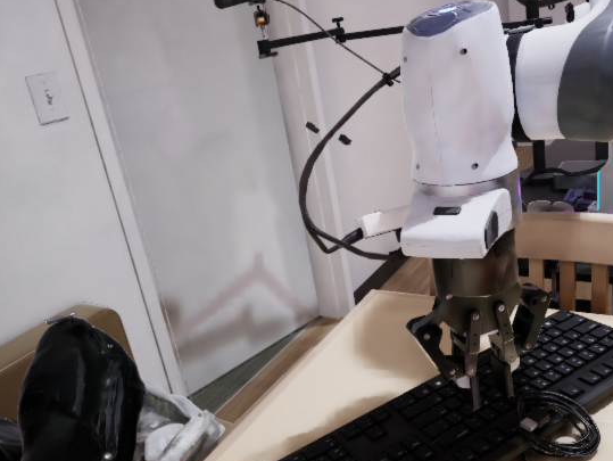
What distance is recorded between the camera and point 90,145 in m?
1.36

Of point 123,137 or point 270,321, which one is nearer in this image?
point 123,137

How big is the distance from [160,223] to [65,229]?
611 mm

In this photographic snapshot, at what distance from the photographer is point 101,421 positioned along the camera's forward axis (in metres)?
0.68

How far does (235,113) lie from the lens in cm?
206.3

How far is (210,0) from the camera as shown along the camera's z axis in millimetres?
1930

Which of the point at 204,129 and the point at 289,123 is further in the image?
the point at 289,123

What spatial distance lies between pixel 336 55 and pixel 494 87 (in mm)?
1924

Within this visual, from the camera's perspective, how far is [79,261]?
135.8 centimetres

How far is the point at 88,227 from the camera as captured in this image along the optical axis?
1.37 m

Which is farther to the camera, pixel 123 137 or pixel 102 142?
pixel 123 137

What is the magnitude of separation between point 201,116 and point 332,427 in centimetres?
151.6

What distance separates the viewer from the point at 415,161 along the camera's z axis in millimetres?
464

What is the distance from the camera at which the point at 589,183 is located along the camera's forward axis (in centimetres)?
126.4

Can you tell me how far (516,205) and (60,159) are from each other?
44.51 inches

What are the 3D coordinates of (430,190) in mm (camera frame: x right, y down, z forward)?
(100, -32, 451)

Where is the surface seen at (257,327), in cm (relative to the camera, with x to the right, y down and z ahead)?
(-19.4, 38.5, 227.7)
